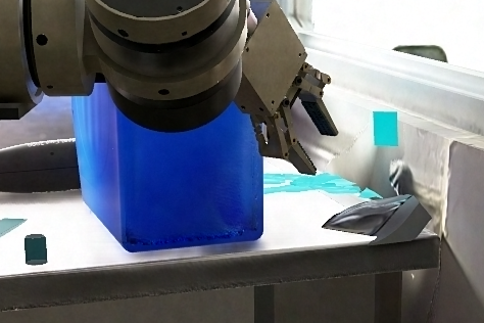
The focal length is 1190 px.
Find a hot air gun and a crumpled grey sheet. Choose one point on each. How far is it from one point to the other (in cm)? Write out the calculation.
Hot air gun: pixel (37, 171), depth ≈ 155.7 cm
Crumpled grey sheet: pixel (400, 220), depth ≈ 132.3 cm
Offset in the image plane ≈ 44.0 cm
Depth offset = 155.7 − 132.3 = 23.4 cm
Straight-line distance = √(offset in the image plane² + depth offset²) = √(44.0² + 23.4²) = 49.8 cm
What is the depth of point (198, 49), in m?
0.825
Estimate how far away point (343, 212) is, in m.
1.420
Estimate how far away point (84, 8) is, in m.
0.868
